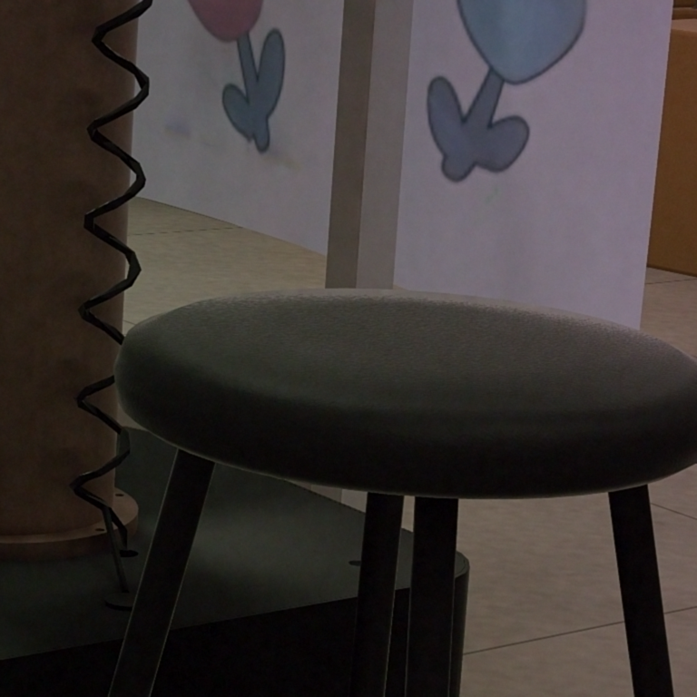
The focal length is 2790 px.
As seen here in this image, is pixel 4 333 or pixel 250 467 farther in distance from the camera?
pixel 4 333

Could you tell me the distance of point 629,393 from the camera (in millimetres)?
1395

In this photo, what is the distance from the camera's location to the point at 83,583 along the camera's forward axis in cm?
175.6

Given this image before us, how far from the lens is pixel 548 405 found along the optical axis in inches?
53.57

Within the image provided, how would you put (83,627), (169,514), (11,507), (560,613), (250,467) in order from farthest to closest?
(560,613) → (11,507) → (83,627) → (169,514) → (250,467)

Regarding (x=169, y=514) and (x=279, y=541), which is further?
(x=279, y=541)

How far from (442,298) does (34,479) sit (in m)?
0.345

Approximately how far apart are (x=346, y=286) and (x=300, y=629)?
1.762 feet

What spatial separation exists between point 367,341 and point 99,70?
1.277 feet

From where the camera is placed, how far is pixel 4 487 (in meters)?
1.797

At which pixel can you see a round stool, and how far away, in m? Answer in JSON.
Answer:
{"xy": [613, 388], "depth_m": 1.401}

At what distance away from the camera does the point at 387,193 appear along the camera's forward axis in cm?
222.1

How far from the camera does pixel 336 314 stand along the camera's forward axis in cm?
152.4

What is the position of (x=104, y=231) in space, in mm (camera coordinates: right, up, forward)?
(-154, 73, 1759)

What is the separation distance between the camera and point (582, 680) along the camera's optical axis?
239.6cm

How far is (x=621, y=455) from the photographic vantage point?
136.3 cm

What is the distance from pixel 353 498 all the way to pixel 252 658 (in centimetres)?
55.1

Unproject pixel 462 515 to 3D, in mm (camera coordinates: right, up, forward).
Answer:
(118, -173, 2885)
